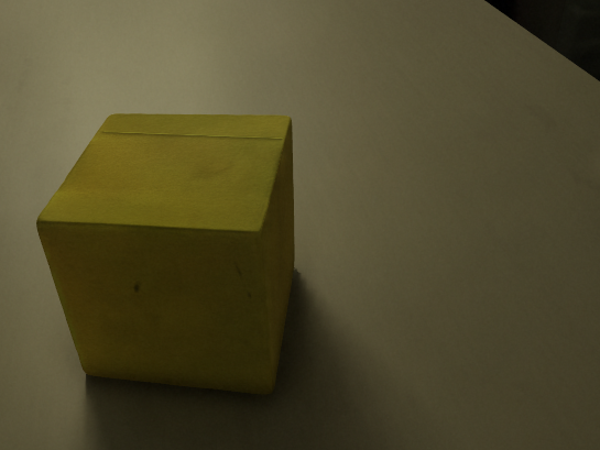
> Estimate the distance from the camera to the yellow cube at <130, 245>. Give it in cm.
16.8 centimeters
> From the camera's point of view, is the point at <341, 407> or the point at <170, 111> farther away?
The point at <170, 111>
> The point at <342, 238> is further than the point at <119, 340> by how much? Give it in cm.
6.4 centimeters
